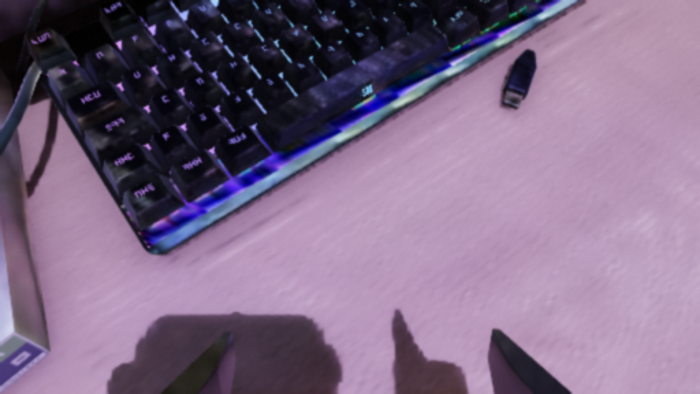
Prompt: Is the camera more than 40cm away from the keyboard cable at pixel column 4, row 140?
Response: No

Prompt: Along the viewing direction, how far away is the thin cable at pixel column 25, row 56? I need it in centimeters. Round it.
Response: Approx. 29cm

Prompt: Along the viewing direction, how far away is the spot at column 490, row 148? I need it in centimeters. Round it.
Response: Approx. 28cm

